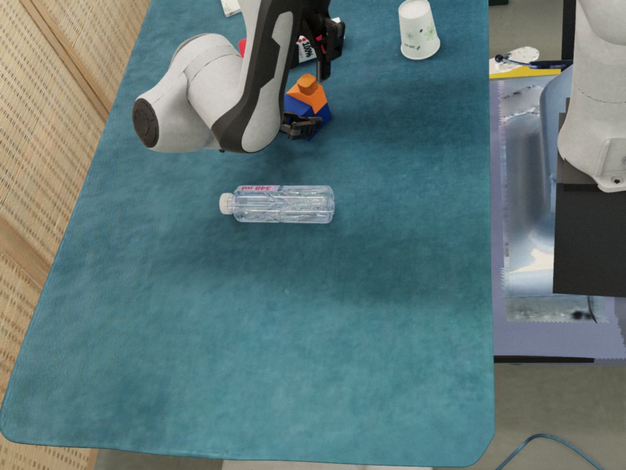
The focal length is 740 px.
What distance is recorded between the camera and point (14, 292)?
1.567 metres

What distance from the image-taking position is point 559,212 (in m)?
1.157

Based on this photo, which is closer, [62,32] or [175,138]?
[175,138]

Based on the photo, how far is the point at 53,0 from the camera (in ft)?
5.742

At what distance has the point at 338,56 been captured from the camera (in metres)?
1.141

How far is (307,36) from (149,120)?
0.962 ft

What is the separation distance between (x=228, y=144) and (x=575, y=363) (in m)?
0.948

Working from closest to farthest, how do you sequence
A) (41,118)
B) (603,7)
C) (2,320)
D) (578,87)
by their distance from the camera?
(603,7) < (578,87) < (2,320) < (41,118)

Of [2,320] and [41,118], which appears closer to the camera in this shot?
[2,320]

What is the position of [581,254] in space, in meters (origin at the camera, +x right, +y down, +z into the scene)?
(0.449, 0.032, 1.240)

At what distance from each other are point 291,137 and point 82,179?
0.862m

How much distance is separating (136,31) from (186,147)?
1168 millimetres

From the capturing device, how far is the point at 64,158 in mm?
1773

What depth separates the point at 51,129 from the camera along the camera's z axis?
172.9 centimetres

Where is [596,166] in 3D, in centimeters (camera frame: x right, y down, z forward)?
(40.1, -9.7, 104.6)

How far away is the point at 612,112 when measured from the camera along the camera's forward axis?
3.210ft

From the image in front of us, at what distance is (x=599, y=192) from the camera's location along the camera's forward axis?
3.602 ft
